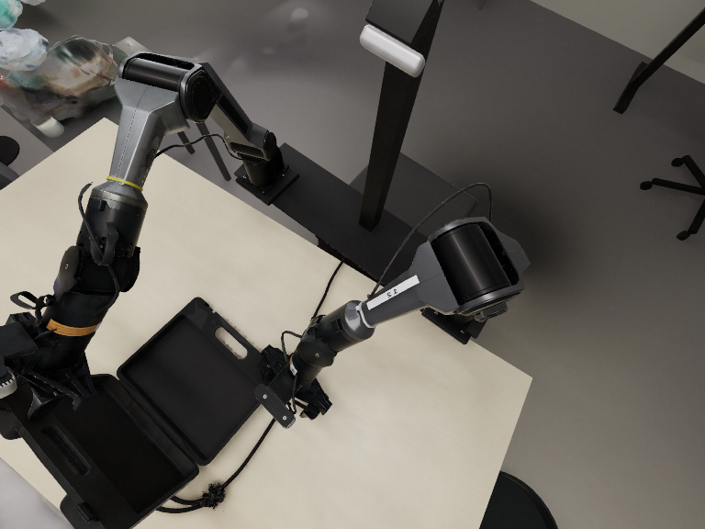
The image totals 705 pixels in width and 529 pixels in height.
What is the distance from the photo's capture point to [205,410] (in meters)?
0.615

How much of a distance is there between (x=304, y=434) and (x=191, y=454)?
0.699 ft

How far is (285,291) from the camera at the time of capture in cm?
72.8

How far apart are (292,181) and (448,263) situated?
0.608 m

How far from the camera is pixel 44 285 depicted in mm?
694

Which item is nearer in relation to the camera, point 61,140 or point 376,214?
point 376,214

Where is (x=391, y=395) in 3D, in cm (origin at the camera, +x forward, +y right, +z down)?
(65.7, 8.6, 28.9)

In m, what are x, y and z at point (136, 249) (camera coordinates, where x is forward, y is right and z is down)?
(0.384, -0.279, -0.020)

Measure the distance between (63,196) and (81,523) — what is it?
782 millimetres

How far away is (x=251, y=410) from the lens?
0.601 metres

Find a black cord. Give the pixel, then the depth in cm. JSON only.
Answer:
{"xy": [214, 498], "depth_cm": 54.4}

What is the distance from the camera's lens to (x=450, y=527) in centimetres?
57.6

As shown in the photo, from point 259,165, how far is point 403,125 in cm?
37.9

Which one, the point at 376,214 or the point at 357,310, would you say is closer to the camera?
the point at 357,310

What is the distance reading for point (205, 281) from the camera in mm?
723

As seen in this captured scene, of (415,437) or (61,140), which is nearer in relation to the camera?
(415,437)

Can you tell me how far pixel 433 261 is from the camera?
1.065 ft

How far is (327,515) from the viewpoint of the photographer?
0.570 metres
